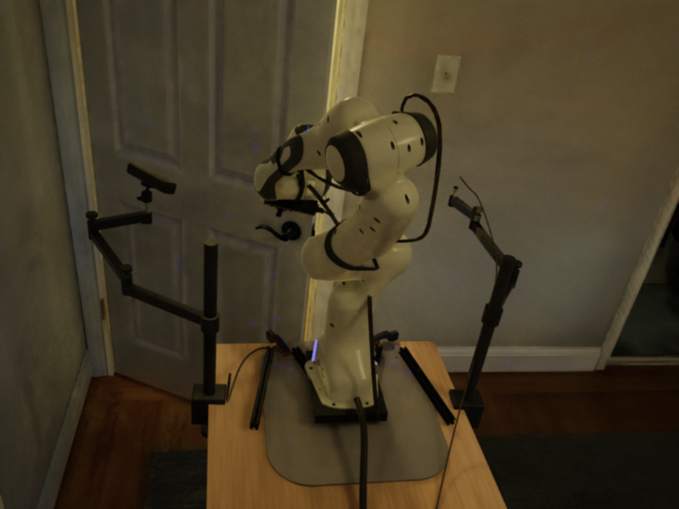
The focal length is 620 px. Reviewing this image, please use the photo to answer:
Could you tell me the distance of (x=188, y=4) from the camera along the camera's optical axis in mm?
1707

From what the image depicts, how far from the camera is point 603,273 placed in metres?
2.654

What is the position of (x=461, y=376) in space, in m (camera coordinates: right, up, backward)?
(0.553, -0.550, -2.814)

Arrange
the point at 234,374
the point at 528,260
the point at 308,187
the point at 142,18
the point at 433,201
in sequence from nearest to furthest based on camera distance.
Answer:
the point at 433,201
the point at 308,187
the point at 234,374
the point at 142,18
the point at 528,260

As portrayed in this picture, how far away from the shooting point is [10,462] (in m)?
1.651

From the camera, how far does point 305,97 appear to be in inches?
67.45

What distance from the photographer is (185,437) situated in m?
2.350

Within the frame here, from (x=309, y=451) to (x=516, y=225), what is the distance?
4.691 feet

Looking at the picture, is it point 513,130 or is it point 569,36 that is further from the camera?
point 513,130

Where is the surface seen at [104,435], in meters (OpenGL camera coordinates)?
(-0.875, -0.673, -2.317)

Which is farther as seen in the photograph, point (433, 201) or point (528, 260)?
point (528, 260)

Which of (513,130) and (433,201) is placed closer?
(433,201)

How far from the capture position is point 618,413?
2.712 metres

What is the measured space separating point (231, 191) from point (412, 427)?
3.023ft

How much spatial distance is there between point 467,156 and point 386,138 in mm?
1240

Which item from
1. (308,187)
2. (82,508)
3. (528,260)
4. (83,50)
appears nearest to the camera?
(308,187)

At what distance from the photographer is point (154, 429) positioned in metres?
2.367

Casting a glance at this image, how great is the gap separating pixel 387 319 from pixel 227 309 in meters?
0.744

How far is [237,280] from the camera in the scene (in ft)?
6.923

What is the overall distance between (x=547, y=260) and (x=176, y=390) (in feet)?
5.267

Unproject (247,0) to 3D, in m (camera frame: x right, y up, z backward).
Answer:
(-0.242, 0.671, -1.643)

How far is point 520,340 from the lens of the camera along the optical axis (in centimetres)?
279.8

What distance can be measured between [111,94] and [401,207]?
1.217 meters
